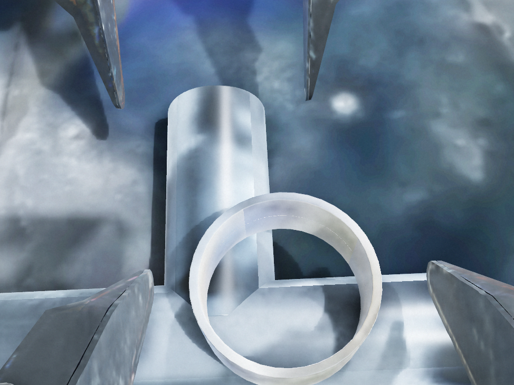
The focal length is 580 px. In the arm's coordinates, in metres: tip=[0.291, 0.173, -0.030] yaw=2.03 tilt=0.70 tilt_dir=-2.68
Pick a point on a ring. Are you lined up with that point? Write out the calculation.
Ring: pixel (232, 229)
Going straight down, the gripper lands at: (287, 291)
Gap right in the picture ≈ -0.014 m
Gap up in the picture ≈ 0.012 m
Picture right, in the arm's axes = (cos(yaw), sin(yaw)) = (cos(2.03), sin(2.03)) = (-0.443, 0.896)
Picture up, in the arm's axes = (-sin(yaw), cos(yaw)) = (-0.896, -0.443)
Move = gap right · picture right + gap up · picture up = -0.014 · (-0.443, 0.896) + 0.012 · (-0.896, -0.443) = (-0.005, -0.018) m
Target = tip + move = (0.291, 0.173) + (-0.005, -0.018) = (0.286, 0.155) m
Distance to move = √((-0.005)² + (-0.018)²) = 0.019 m
Lined up (within 0.02 m)? 0.019 < 0.02, so yes
